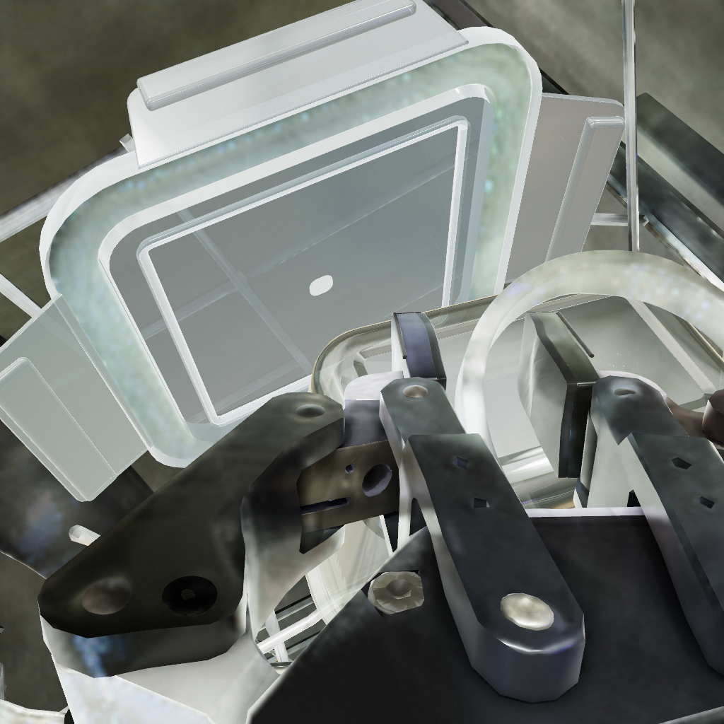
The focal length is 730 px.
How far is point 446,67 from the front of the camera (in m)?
0.185

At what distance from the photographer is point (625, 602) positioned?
0.285 ft

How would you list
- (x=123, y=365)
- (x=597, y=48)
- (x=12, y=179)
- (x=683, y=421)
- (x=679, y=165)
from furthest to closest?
(x=12, y=179) → (x=597, y=48) → (x=679, y=165) → (x=123, y=365) → (x=683, y=421)

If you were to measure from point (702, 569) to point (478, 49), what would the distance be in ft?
0.481

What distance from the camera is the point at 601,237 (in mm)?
426

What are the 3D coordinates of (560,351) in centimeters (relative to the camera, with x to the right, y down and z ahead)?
(4.0, -0.2, 14.9)

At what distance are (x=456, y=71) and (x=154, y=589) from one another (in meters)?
0.152

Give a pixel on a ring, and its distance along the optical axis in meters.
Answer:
[664, 275], 0.213 meters

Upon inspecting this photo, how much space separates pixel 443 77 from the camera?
0.187 m

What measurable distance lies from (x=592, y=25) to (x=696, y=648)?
0.286 meters

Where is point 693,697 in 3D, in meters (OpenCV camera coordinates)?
(0.034, 0.034, 0.074)

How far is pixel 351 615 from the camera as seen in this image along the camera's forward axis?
8.5 cm

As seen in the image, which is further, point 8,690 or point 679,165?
point 8,690

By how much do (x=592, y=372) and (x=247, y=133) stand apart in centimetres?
9.6

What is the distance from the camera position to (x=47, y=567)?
30.0 centimetres

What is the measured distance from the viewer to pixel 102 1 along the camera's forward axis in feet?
2.088

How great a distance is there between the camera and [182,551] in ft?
0.297

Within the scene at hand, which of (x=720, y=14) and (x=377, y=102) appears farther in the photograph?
(x=720, y=14)
